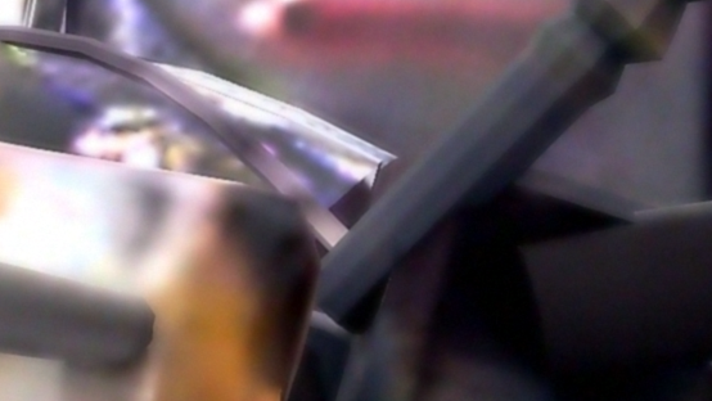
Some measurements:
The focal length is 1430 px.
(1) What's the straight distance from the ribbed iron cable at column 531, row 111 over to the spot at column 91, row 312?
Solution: Straight-line distance, the ribbed iron cable at column 531, row 111 to the spot at column 91, row 312: 6.2 cm.
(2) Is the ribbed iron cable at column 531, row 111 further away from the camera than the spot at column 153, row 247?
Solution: Yes
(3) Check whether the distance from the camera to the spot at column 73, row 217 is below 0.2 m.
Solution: Yes
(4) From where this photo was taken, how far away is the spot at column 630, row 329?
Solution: The camera sees the spot at column 630, row 329 at a depth of 15.4 cm.
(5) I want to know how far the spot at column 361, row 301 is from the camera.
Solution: The camera sees the spot at column 361, row 301 at a depth of 16.1 cm.
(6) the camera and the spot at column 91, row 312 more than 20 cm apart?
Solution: No
